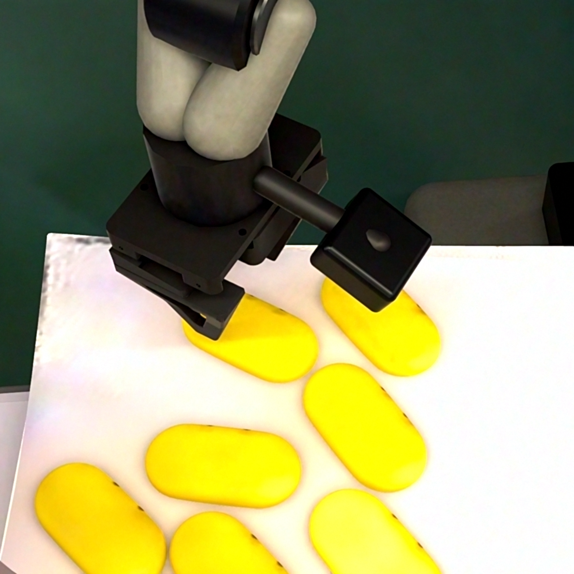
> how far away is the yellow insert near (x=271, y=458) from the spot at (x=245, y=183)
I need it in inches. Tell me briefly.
Around 6.0 inches, point to point.
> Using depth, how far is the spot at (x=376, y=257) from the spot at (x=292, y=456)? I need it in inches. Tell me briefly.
Best guess: 5.2 inches.
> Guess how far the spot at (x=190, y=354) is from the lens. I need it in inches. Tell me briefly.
That's 27.9 inches.
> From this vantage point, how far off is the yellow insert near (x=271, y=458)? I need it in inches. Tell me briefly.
25.9 inches from the camera.
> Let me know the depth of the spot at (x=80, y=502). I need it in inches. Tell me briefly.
I'd estimate 25.5 inches.
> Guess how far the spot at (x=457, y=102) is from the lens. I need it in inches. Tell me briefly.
74.1 inches from the camera.
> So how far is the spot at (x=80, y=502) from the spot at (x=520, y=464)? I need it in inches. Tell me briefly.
Close to 8.9 inches.
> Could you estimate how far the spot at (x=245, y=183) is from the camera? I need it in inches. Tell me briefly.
Depth: 23.3 inches.
